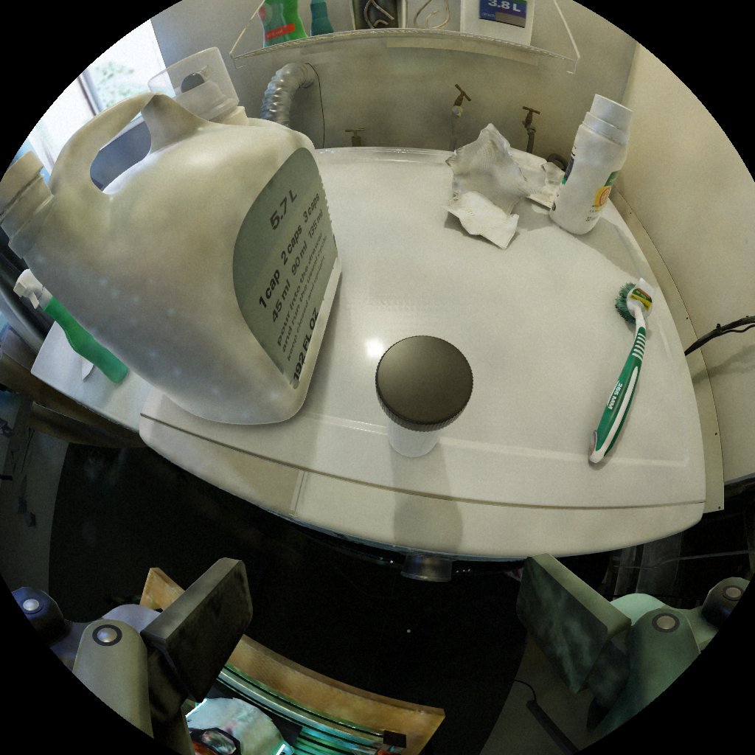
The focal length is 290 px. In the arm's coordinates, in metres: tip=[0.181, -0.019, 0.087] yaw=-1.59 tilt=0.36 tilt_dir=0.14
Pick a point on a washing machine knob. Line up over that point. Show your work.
Washing machine knob: at (413, 565)
Spot straight below the gripper: (391, 537)
Error right in the picture: about 0.021 m
Error up in the picture: about -0.037 m
Picture right, in the arm's axes = (cos(yaw), sin(yaw)) = (cos(-1.59), sin(-1.59)) = (-0.019, -1.000)
Picture up, in the arm's axes = (-sin(yaw), cos(yaw)) = (1.000, -0.019)
Move = error right * picture right + error up * picture up = 0.021 * (-0.019, -1.000) + (-0.037) * (1.000, -0.019) = (-0.037, -0.020) m
Goal = tip + move = (0.181, -0.019) + (-0.037, -0.020) = (0.144, -0.039) m
Distance to move = sqrt((-0.037)^2 + (-0.020)^2) = 0.042 m
Already lined up (within 0.02 m)? 0.042 >= 0.02, so no
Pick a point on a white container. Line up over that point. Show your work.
White container: at (253, 288)
Spot straight below the gripper: (391, 537)
Error right in the picture: about -0.074 m
Error up in the picture: about 0.133 m
Picture right, in the arm's axes = (cos(yaw), sin(yaw)) = (cos(-1.59), sin(-1.59)) = (-0.019, -1.000)
Picture up, in the arm's axes = (-sin(yaw), cos(yaw)) = (1.000, -0.019)
Move = error right * picture right + error up * picture up = -0.074 * (-0.019, -1.000) + 0.133 * (1.000, -0.019) = (0.134, 0.071) m
Goal = tip + move = (0.181, -0.019) + (0.134, 0.071) = (0.315, 0.052) m
Distance to move = sqrt(0.134^2 + 0.071^2) = 0.152 m
Already lined up (within 0.02 m)? 0.152 >= 0.02, so no
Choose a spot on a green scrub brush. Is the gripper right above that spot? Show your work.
Green scrub brush: at (618, 399)
Spot straight below the gripper: (391, 537)
Error right in the picture: about 0.212 m
Error up in the picture: about 0.093 m
Picture right, in the arm's axes = (cos(yaw), sin(yaw)) = (cos(-1.59), sin(-1.59)) = (-0.019, -1.000)
Picture up, in the arm's axes = (-sin(yaw), cos(yaw)) = (1.000, -0.019)
Move = error right * picture right + error up * picture up = 0.212 * (-0.019, -1.000) + 0.093 * (1.000, -0.019) = (0.089, -0.214) m
Goal = tip + move = (0.181, -0.019) + (0.089, -0.214) = (0.270, -0.233) m
Distance to move = sqrt(0.089^2 + (-0.214)^2) = 0.232 m
Lined up (within 0.02 m)? 0.232 >= 0.02, so no
